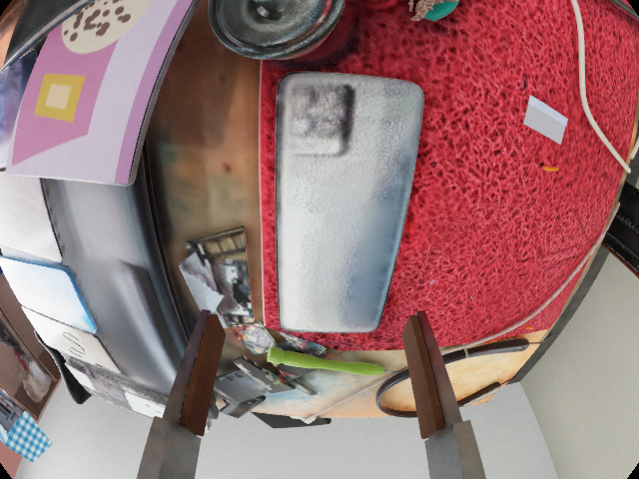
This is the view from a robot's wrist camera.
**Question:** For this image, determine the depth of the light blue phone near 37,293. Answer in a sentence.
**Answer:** The camera is separated from the light blue phone near 37,293 by 6.6 inches.

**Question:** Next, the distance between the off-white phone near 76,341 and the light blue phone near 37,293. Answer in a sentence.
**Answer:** From the off-white phone near 76,341 to the light blue phone near 37,293 it is 2.8 inches.

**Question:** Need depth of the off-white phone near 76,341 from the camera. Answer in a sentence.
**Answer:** The off-white phone near 76,341 sits 7.9 inches from the camera.

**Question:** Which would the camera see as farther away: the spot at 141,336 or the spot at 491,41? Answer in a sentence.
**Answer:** Measured from the camera, the farther of the spot at 141,336 and the spot at 491,41 is the spot at 141,336.

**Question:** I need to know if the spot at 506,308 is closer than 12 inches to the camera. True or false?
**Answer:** True

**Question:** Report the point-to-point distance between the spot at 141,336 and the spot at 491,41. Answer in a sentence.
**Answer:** The distance separating the spot at 141,336 and the spot at 491,41 is roughly 12.7 inches.

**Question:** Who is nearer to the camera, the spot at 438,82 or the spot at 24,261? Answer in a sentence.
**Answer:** Comparing the spot at 438,82 with the spot at 24,261, the nearer to the camera is the spot at 438,82.

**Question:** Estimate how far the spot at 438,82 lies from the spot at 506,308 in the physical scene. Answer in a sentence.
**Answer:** As the crow flies, the spot at 506,308 to the spot at 438,82 is 7.5 inches.

